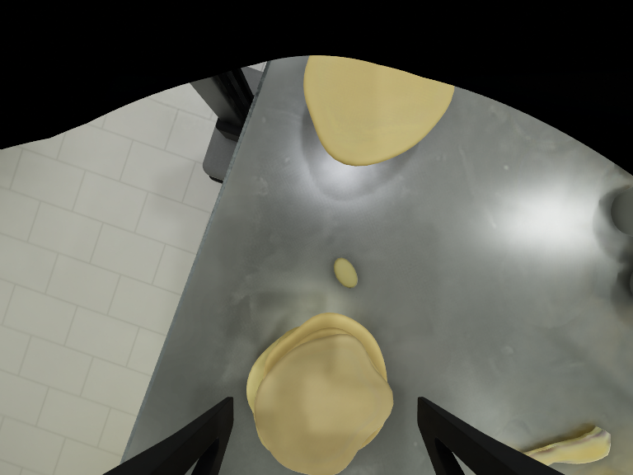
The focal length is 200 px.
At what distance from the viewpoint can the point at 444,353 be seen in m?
0.137

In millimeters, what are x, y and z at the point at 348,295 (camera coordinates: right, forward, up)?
(21, 136, -39)

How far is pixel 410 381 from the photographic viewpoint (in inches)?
5.40

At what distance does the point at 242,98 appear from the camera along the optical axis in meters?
0.624

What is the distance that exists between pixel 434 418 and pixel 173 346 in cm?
15.4

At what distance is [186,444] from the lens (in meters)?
0.065

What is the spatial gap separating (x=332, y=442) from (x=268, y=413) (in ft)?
0.122

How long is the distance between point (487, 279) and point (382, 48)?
17.0 cm

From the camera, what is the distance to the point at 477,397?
0.137 meters

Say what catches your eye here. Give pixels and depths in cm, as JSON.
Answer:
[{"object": "curved yellow dough strip", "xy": [590, 445], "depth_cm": 13.1}, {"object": "yellow dough disc", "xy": [311, 431], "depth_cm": 10.6}, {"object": "stacked dough disc", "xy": [376, 355], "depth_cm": 11.5}]

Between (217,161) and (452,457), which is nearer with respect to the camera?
(452,457)

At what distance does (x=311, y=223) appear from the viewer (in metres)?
0.136

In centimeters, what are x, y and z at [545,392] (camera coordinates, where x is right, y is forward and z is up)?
(15.4, 13.7, -10.5)

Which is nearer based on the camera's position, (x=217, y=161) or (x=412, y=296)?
(x=412, y=296)

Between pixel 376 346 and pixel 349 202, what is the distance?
0.088 m

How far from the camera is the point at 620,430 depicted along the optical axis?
138mm

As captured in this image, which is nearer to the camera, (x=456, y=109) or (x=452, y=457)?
(x=452, y=457)

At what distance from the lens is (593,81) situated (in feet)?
0.042
